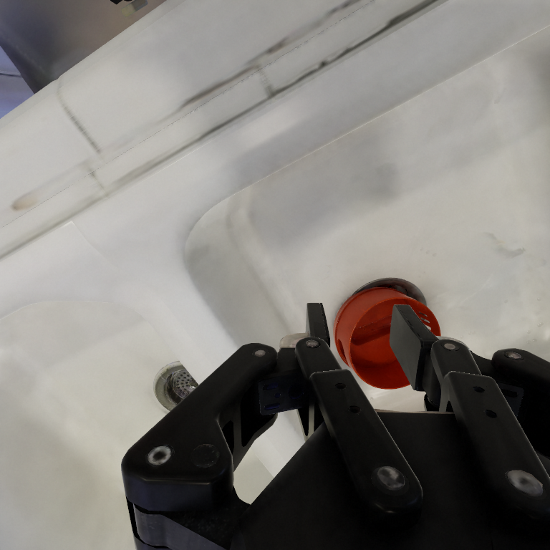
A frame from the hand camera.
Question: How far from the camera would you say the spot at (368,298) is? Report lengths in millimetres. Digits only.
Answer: 428

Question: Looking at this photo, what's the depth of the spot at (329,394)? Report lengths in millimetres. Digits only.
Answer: 87

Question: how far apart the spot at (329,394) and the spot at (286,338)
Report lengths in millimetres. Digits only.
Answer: 49

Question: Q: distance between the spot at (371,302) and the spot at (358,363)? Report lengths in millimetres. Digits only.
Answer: 111

